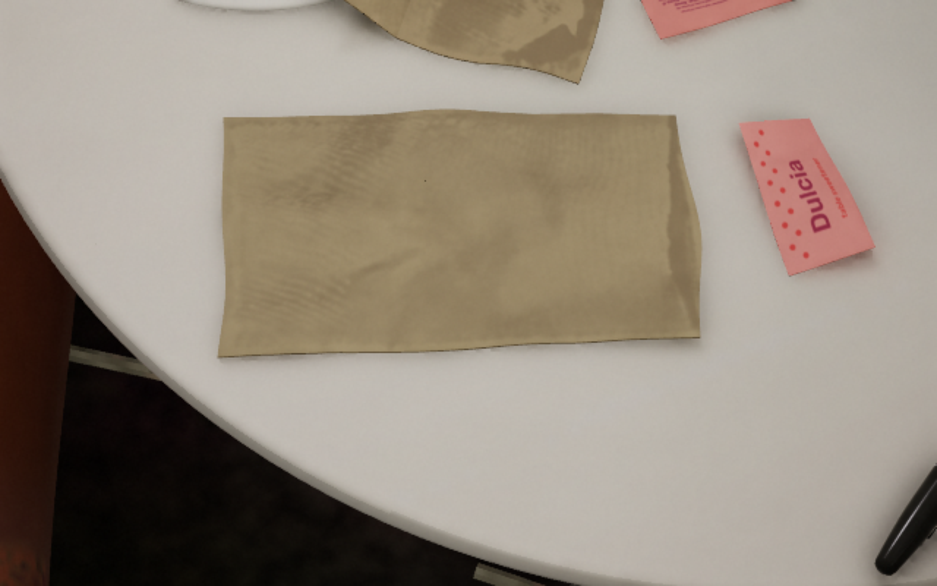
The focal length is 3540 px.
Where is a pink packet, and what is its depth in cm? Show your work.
Pixel: (803, 216)
Endpoints: (763, 200), (840, 174)
Size in pixels = √((840 - 763)² + (200 - 174)²) = 81 px
True size ≈ 3.1 cm
Depth = focal length × true size / size in pixels = 3540 × 3.1 / 81 = 135.5 cm
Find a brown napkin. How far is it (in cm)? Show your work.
Pixel: (346, 245)
Endpoints: (222, 236), (699, 223)
Size in pixels = √((699 - 222)² + (236 - 223)²) = 477 px
True size ≈ 17.2 cm
Depth = focal length × true size / size in pixels = 3540 × 17.2 / 477 = 127.6 cm
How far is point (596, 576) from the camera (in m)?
1.21
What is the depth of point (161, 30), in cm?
131.3
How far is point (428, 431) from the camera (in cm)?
123.6
